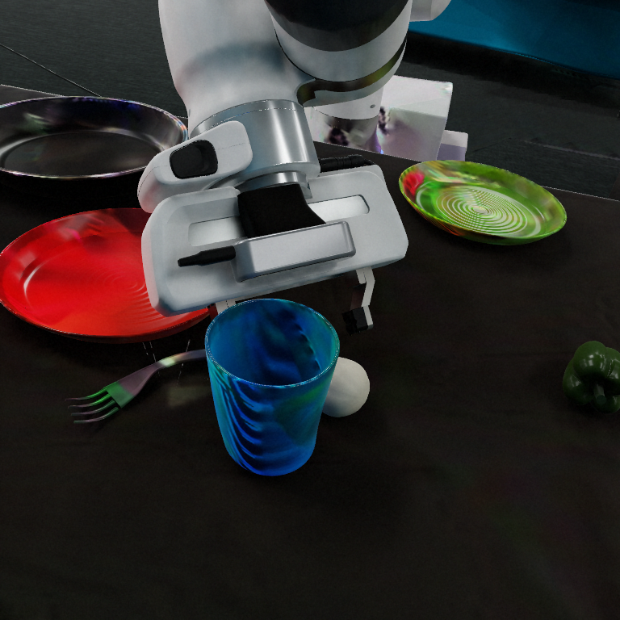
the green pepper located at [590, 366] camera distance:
16 inches
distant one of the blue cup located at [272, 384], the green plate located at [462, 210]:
the green plate
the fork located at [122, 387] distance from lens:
16 inches
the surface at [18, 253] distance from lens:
19 inches
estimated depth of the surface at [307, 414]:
13 inches
